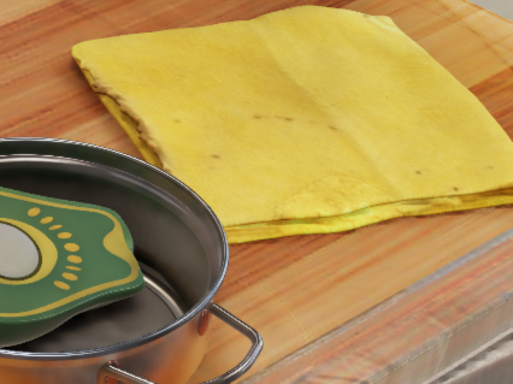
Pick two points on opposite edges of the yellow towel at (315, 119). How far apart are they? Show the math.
Actual size ≈ 10.6 cm
Endpoints: (137, 148), (473, 94)
Size in the image = √((473 − 137)² + (148 − 94)²) = 340 px
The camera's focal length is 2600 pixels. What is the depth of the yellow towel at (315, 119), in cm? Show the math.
Depth = focal length × actual size ÷ size in the image = 2600 × 10.6 ÷ 340 = 81.1 cm
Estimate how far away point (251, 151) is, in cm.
75.8
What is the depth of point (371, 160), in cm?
75.7
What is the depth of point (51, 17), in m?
0.83
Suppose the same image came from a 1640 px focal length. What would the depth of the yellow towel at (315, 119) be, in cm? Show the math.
Depth = focal length × actual size ÷ size in the image = 1640 × 10.6 ÷ 340 = 51.1 cm
